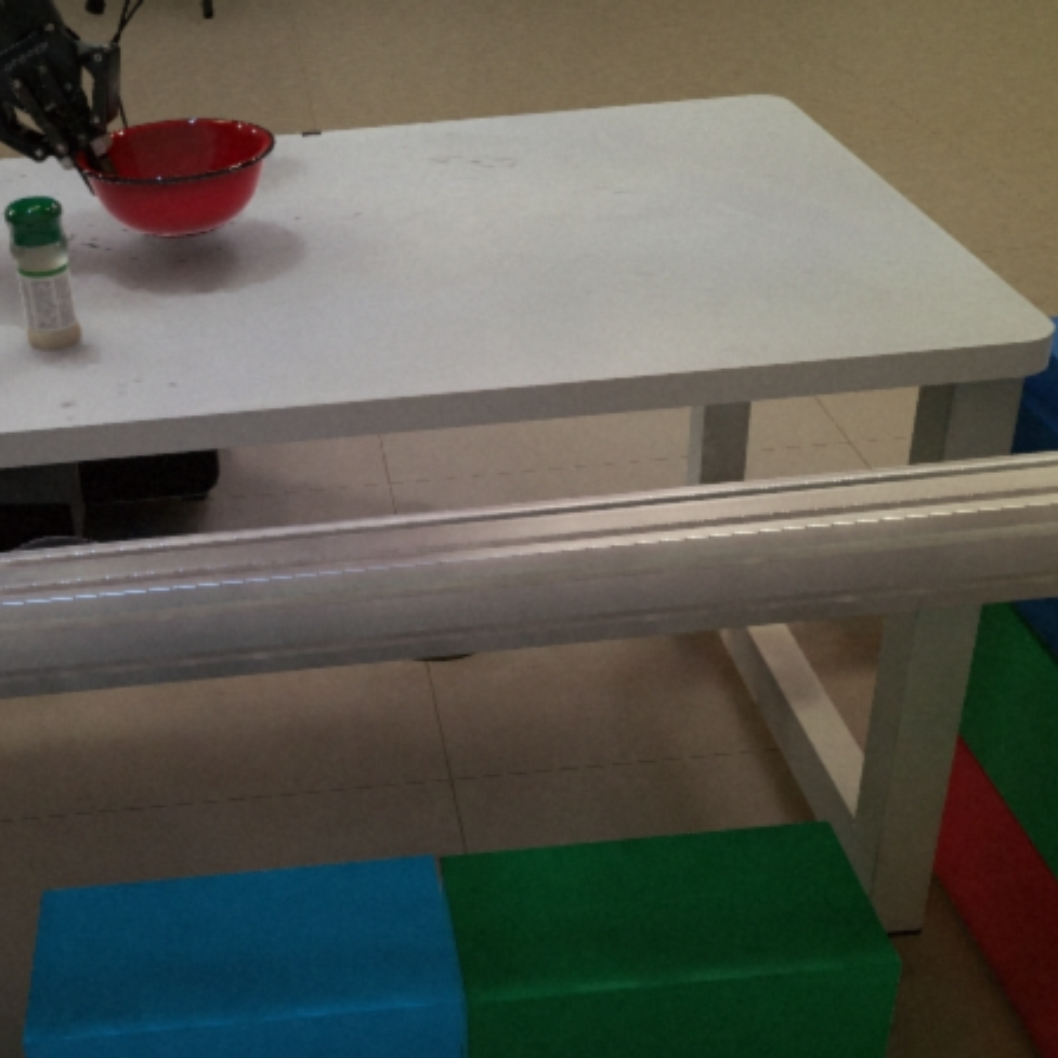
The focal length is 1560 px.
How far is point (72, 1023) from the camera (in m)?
1.08
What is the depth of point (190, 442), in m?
1.00
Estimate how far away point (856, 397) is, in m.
2.13
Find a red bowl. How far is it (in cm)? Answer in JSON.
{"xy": [166, 185], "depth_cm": 115.2}
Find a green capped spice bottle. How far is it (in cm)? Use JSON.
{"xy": [38, 301], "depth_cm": 107.1}
